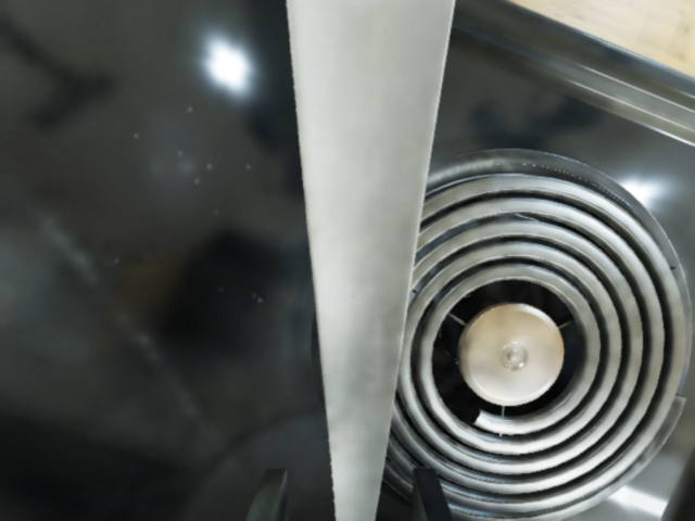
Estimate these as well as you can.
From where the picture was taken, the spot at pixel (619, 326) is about 15 cm away.
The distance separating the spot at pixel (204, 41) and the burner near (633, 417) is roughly 32 cm.
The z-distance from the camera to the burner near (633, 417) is 15 cm.
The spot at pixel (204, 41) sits 15 cm from the camera.
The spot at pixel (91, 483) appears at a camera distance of 16 cm.
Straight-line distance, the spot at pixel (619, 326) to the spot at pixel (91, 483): 32 cm.
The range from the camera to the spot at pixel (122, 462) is 16 cm.
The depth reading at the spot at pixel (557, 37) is 14 cm.
